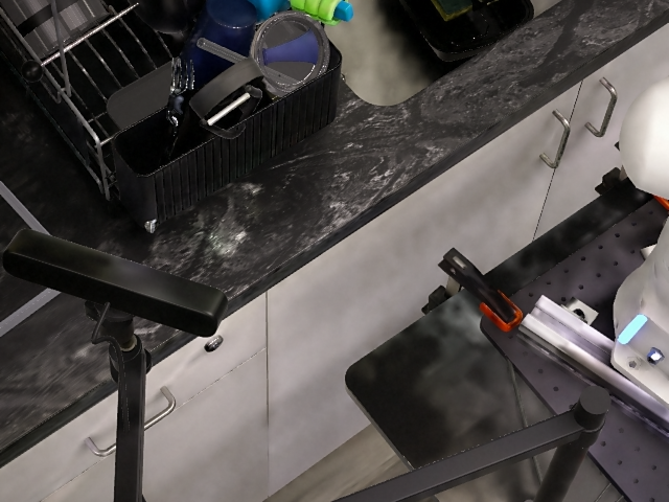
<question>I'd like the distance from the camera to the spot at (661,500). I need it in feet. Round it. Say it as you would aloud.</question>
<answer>Five feet.</answer>
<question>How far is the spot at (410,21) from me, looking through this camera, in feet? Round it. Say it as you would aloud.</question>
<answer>Seven feet.</answer>
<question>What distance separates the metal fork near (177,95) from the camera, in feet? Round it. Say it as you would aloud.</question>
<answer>Five feet.</answer>
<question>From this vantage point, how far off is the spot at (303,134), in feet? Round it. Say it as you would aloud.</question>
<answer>Six feet.</answer>
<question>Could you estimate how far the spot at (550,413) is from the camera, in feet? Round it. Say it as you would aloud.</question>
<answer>Five feet.</answer>
